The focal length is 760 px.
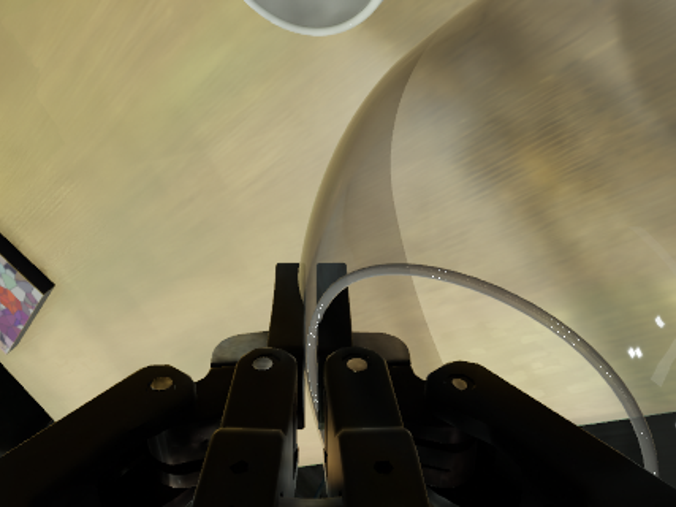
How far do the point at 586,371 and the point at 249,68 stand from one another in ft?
0.940

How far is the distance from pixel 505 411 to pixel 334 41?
33.9cm

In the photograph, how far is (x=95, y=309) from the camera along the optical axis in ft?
2.579

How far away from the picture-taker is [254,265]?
1.964 feet

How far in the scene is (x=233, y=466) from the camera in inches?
4.52

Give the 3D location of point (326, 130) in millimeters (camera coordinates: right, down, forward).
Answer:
(-7, -77, 477)

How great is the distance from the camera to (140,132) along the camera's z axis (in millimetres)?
575

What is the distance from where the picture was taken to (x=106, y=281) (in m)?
0.738

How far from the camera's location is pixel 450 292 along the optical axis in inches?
19.85

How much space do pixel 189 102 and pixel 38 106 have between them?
0.176 meters

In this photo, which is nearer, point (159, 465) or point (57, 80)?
point (159, 465)

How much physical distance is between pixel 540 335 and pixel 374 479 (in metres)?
0.393

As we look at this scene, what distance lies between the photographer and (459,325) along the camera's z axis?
20.39 inches

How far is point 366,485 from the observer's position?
111 millimetres

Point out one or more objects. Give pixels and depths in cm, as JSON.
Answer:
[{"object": "colorful book", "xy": [2, 306], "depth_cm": 86.3}]

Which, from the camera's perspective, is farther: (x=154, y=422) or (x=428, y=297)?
(x=428, y=297)

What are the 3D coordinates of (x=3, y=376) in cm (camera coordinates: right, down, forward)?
(-55.1, 20.2, 123.3)

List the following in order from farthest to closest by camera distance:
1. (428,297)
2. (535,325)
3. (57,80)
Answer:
(57,80), (428,297), (535,325)
